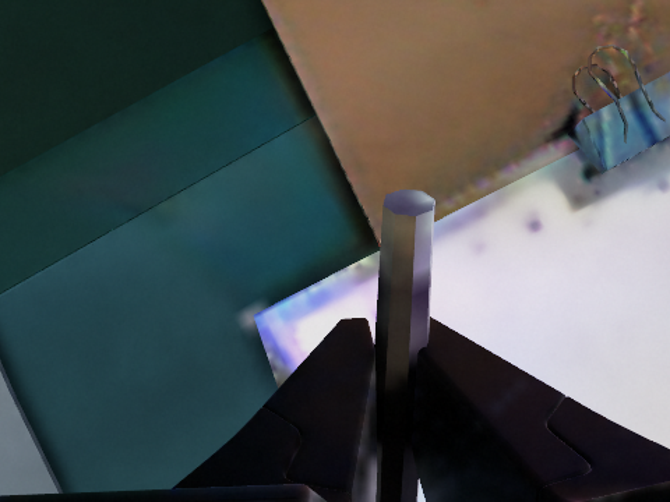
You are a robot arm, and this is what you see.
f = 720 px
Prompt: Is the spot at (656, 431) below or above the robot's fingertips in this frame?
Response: Below.

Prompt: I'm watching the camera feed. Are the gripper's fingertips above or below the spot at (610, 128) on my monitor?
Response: Below.

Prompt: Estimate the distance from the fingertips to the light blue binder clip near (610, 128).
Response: 7.0 in.

